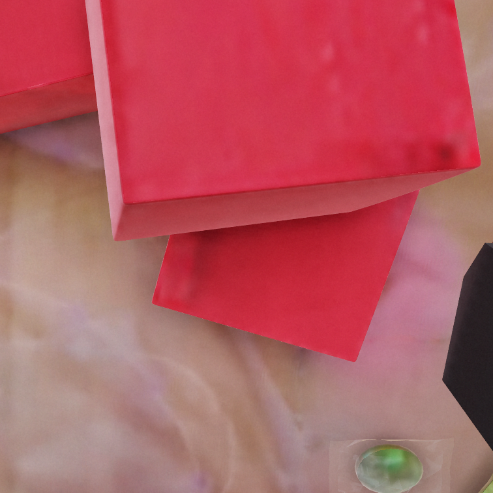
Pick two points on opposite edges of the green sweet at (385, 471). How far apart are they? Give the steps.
Real size ≈ 5.0 cm
Endpoints: (328, 472), (449, 470)
Size in the image = sqrt((449 - 328)^2 + (472 - 470)^2) = 121 px
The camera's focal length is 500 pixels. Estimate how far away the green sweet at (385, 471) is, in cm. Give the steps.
Distance = focal length * real size / size in the image = 500 * 5.0 / 121 = 20.7 cm
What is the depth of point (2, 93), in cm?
13.6
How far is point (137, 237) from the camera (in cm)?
12.3
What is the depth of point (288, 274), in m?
0.15
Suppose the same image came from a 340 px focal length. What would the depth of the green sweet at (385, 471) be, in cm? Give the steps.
Distance = focal length * real size / size in the image = 340 * 5.0 / 121 = 14.0 cm
